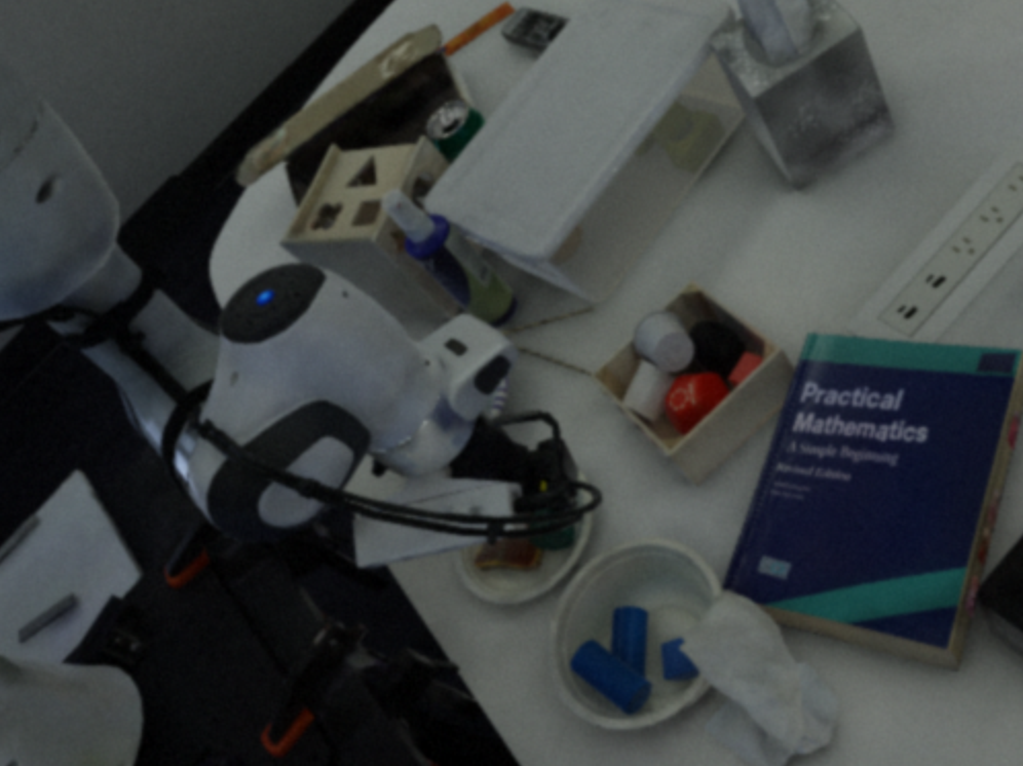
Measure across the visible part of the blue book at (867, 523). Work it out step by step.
True size ≈ 24.5 cm
Edges: (837, 640), (914, 343)
Apparent size = √((914 − 837)² + (640 − 343)²) = 307 px
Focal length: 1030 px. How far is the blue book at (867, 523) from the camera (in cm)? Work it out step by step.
Depth = focal length × true size ÷ apparent size = 1030 × 24.5 ÷ 307 = 82.2 cm
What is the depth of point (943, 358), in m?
0.81
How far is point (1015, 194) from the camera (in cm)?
90.9
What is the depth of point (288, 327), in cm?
62.2
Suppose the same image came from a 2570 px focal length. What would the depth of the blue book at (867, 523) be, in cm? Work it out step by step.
Depth = focal length × true size ÷ apparent size = 2570 × 24.5 ÷ 307 = 205.1 cm
